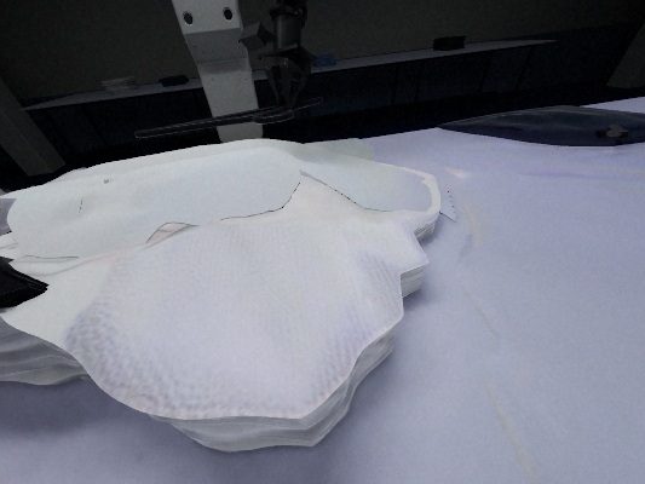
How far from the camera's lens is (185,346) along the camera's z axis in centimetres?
18.2

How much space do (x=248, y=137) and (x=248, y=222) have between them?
85.0 centimetres

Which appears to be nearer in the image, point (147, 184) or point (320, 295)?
point (320, 295)

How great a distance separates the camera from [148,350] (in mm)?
177

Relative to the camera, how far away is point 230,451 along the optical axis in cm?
23.1

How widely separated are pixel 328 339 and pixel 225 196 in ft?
0.75

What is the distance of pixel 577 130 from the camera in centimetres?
70.3

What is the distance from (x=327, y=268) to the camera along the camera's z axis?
0.910ft

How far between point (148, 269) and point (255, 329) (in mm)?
122

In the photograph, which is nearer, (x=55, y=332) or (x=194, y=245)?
(x=55, y=332)

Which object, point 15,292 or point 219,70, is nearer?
point 15,292

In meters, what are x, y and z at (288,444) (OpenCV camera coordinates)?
(-0.033, 0.195, 0.228)

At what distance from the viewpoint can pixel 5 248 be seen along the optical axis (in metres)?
0.27

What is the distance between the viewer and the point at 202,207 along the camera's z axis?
298 mm

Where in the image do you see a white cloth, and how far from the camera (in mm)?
(191, 350), 180 mm

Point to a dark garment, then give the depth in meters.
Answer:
(627,127), 0.690 meters

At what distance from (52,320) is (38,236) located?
0.17 m

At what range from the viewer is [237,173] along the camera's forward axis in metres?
0.36

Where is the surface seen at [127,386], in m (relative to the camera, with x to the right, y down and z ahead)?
(-0.138, 0.102, 0.160)
